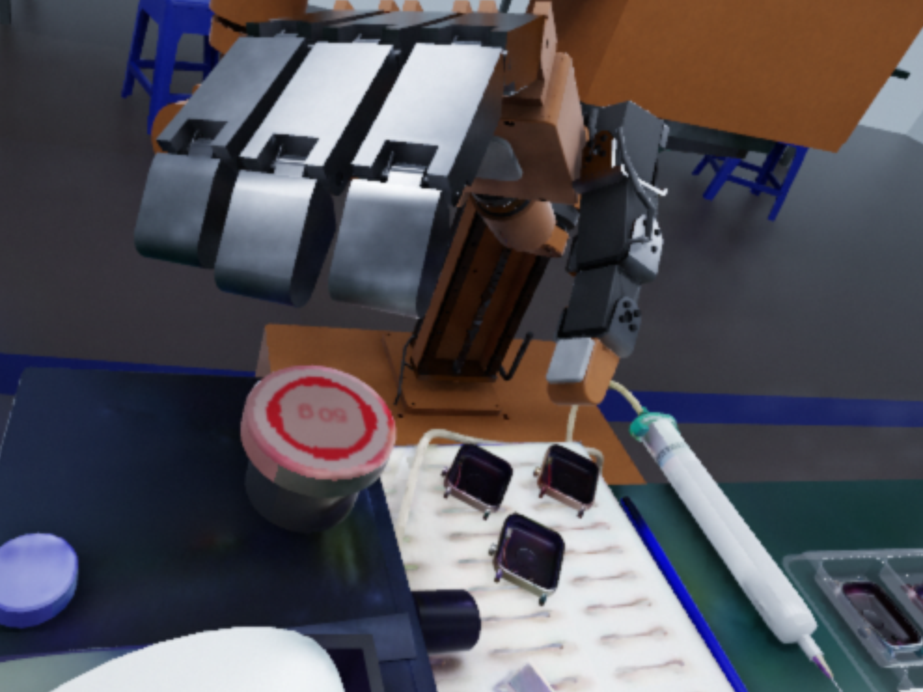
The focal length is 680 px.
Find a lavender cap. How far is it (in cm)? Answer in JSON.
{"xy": [32, 594], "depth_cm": 23.2}
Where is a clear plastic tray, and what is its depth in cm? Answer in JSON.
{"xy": [892, 679], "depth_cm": 38.7}
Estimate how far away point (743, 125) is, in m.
0.623
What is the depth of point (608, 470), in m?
1.083
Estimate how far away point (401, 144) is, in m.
0.213
